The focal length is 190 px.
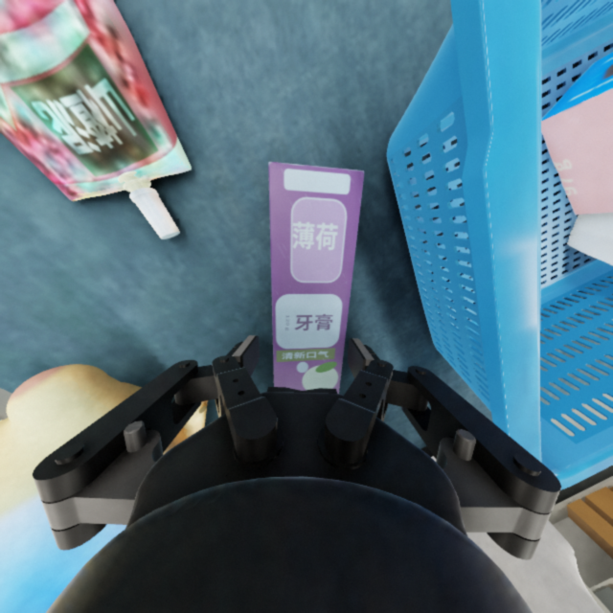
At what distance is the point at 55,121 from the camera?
95 millimetres

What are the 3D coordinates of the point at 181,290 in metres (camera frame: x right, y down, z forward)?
(-0.099, -0.013, 0.149)

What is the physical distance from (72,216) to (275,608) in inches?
8.12

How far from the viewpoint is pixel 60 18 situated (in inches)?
3.29

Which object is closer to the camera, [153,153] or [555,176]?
[153,153]

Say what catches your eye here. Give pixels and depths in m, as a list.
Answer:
- purple box (305,357): 0.144 m
- blue basket (498,78): 0.043 m

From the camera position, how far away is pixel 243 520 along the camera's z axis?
0.067 ft

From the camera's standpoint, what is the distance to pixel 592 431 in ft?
0.388

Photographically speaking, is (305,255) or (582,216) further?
(582,216)

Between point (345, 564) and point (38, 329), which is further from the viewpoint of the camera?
point (38, 329)

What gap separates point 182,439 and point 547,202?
0.362m

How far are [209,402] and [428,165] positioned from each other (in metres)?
0.246

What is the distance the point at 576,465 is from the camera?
4.40 inches

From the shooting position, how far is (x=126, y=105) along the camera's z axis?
0.322 feet

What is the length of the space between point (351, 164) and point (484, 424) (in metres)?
0.164

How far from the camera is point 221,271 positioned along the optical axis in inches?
5.86

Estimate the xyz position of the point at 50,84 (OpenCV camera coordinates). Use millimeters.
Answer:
(-121, -104, 88)

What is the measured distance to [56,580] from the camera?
8.5 centimetres
